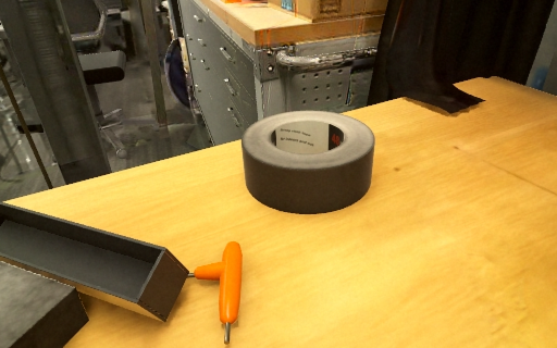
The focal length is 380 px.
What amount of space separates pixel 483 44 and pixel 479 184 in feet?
1.144

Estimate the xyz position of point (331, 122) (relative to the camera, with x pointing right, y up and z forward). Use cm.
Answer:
(5.3, 5.2, 38.9)

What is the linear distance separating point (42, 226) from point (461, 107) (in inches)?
19.14

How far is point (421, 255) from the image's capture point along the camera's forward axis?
0.944 feet

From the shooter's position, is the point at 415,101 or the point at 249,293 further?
the point at 415,101

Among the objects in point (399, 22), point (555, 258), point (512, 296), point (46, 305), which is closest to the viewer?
point (46, 305)

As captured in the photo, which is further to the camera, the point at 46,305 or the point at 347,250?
the point at 347,250

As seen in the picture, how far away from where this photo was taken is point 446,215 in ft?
1.069

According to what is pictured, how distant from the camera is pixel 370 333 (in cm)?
23.3

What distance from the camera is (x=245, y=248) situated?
30.2 cm

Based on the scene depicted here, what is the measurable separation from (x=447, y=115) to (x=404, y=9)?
16.4cm

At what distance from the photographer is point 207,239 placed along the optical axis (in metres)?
0.313

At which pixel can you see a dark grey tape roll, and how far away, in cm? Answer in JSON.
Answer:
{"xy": [335, 159], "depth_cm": 32.4}

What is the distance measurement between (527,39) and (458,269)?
1.549 feet

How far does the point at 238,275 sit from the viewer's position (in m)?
0.262

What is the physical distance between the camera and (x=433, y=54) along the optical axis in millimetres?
576

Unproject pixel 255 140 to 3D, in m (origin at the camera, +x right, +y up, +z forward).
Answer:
(-0.022, 0.031, 0.361)

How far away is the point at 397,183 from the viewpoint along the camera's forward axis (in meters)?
0.371
